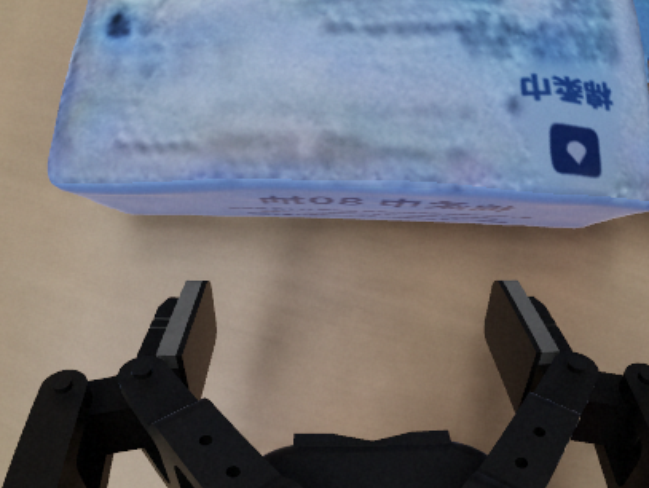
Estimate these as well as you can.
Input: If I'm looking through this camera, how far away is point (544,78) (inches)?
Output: 6.0
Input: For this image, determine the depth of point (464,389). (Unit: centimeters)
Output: 21.3
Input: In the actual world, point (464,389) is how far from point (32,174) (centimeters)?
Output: 23.0
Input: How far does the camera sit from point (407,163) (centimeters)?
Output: 15.1
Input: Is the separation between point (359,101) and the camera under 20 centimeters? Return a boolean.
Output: True
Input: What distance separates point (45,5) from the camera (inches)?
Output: 9.1
